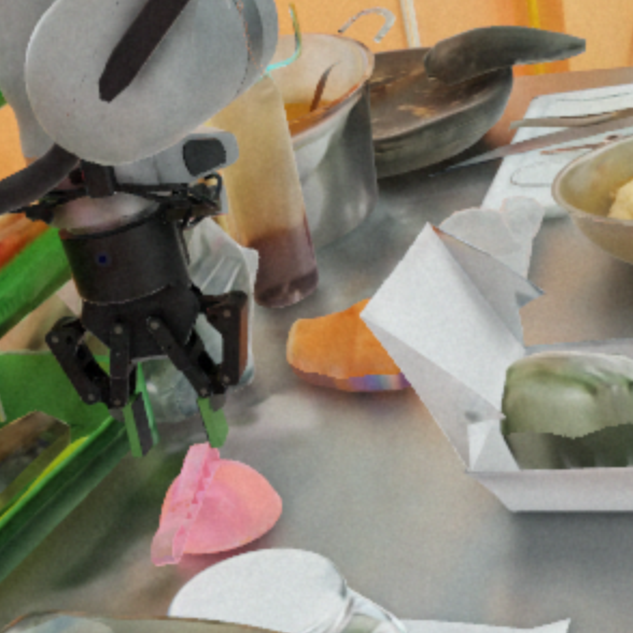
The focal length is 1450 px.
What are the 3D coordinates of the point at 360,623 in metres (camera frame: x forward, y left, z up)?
(0.891, -0.027, -0.189)

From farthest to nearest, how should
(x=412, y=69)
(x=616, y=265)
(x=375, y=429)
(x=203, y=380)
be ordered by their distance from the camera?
(x=412, y=69)
(x=616, y=265)
(x=375, y=429)
(x=203, y=380)

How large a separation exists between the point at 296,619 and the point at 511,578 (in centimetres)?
14.8

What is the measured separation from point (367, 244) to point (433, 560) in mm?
598

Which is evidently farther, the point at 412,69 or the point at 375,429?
the point at 412,69

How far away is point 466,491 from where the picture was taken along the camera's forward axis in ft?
3.41

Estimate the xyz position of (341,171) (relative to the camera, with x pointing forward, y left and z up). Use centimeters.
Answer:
(151.9, -2.5, 15.0)

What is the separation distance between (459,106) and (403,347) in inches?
32.02

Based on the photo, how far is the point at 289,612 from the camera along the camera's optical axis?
0.89 metres

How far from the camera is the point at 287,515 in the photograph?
106.2cm

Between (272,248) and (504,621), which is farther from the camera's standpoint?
(272,248)

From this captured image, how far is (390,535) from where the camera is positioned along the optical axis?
100.8 cm

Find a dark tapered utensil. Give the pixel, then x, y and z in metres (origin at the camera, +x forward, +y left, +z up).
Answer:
[517, 44], at (1.712, -0.229, 0.311)

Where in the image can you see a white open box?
[418,321]

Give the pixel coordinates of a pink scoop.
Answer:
[190,515]

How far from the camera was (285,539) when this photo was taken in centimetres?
103.3

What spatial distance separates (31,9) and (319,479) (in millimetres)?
429

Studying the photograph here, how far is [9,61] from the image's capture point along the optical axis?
864mm

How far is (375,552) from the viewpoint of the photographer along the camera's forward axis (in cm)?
99.3

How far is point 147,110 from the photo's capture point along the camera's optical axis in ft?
2.48
